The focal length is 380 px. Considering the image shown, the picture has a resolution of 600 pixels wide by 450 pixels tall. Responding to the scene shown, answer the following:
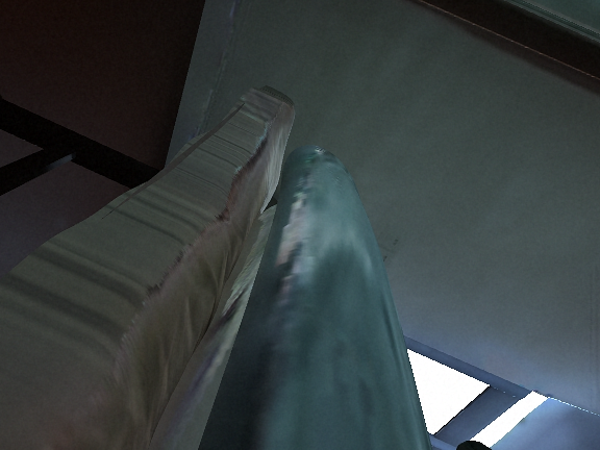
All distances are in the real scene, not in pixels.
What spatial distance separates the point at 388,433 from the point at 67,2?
0.775 meters

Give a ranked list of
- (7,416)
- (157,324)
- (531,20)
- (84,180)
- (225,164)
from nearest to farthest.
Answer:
(7,416) → (157,324) → (225,164) → (84,180) → (531,20)

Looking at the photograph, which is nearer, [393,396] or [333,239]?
[393,396]

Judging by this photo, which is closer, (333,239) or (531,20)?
(333,239)

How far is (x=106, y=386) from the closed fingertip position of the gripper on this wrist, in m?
0.065

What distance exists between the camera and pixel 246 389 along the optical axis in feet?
0.223

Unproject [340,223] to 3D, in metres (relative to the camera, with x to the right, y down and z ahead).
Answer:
(0.015, -0.001, 0.146)

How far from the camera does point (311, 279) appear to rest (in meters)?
0.100

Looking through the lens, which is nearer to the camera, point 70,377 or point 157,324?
point 70,377

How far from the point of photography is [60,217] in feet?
2.781

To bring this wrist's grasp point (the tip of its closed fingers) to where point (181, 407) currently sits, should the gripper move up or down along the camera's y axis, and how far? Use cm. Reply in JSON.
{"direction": "down", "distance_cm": 3.5}

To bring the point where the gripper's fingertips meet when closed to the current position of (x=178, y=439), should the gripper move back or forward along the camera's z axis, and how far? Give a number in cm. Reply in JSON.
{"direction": "forward", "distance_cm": 8.1}

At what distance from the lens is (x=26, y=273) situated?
0.449 ft

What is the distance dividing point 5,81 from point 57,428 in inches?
25.04

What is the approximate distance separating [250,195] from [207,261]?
114 mm

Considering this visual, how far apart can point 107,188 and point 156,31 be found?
43.5cm

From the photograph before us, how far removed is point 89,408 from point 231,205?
0.181m

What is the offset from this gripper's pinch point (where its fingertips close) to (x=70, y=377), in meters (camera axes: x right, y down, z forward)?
(-0.062, -0.011, 0.025)

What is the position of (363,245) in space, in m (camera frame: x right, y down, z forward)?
(0.023, 0.008, 0.145)

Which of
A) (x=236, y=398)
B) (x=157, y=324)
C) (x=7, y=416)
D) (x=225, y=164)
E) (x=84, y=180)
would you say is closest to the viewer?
(x=236, y=398)

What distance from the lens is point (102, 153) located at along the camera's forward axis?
540mm

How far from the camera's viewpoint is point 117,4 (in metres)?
0.731

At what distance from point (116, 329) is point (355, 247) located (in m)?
0.093

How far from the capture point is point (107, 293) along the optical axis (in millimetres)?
146

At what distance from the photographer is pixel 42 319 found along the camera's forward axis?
125 millimetres

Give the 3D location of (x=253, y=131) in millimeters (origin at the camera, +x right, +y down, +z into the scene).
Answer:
(-50, -100, 406)

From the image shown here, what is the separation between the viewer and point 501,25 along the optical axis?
1118 mm
